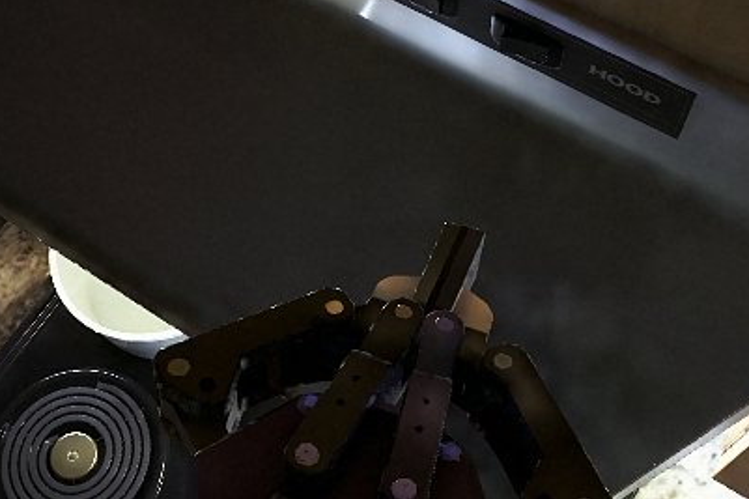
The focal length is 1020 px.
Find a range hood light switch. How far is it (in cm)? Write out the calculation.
Position in the image: (533, 51)
Edge pixels: (500, 39), (547, 51)
Span in the image = √((547 − 500)² + (51 − 39)²) = 49 px
Real span ≈ 1.8 cm
Distance = focal length × real span / span in the image = 1020 × 1.8 / 49 = 37.5 cm
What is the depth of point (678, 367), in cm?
39.9
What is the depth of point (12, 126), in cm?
49.3
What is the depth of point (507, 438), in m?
0.29
